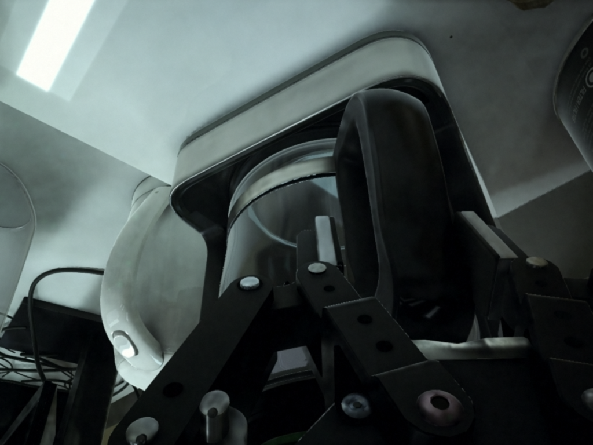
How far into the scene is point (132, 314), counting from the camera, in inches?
15.4 inches

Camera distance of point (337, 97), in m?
0.253 metres

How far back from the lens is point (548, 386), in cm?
7.7 centimetres

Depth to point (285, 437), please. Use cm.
19.3 centimetres

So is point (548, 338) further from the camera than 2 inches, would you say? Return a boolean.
True

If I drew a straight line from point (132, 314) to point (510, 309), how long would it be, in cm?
34.3 centimetres

